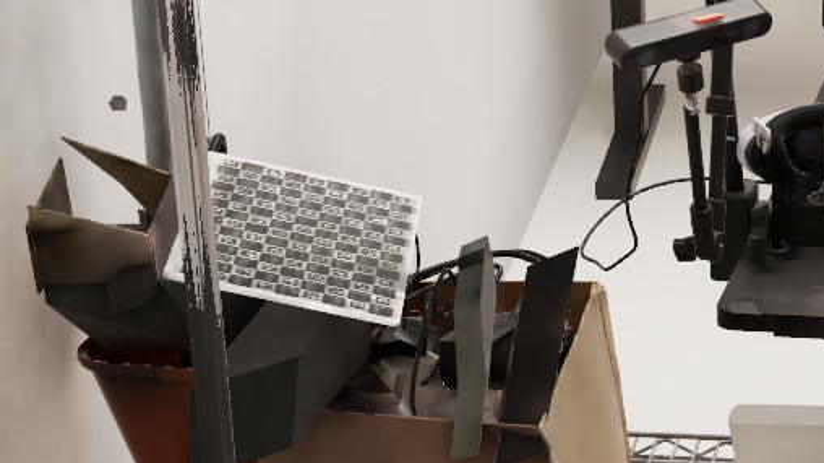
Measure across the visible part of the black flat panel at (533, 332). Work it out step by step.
True size ≈ 4.2 cm
Edge pixels: (514, 329), (562, 338)
Size in the image = √((562 - 514)² + (338 - 329)²) = 49 px
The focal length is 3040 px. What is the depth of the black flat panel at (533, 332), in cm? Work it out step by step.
Distance from the camera = focal length · true size / size in the image = 3040 · 4.2 / 49 = 260.6 cm
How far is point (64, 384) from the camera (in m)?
2.866
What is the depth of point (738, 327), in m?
3.127
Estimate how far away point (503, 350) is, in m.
2.637
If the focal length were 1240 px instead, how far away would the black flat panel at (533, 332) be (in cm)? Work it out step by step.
Distance from the camera = focal length · true size / size in the image = 1240 · 4.2 / 49 = 106.3 cm
